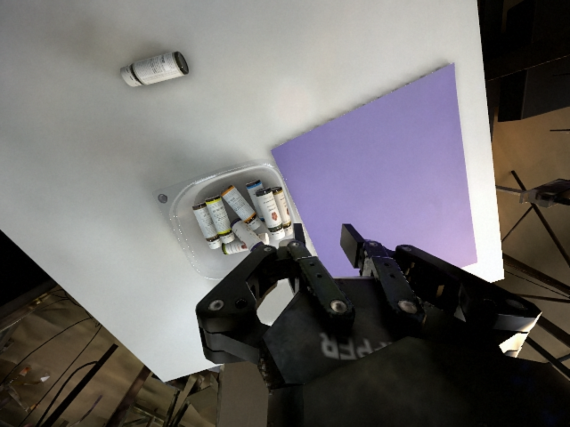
The photo places the white bottle near 215,211 at a depth of 29.2 cm.
Measured from the camera, point 21,299 is 109.1 cm away.
Looking through the camera, point 473,123 is about 26.6 cm away.
Point 344,260 sits 34.5 cm from the camera.
The photo places point 6,97 at a depth of 26.7 cm.
The segment joining point 6,97 and the white bottle near 215,211 has a length of 33.0 cm.
Depth comparison of point 300,209 and point 328,113: the farther is point 300,209.
Point 476,251 appears at a camera distance of 33.5 cm.
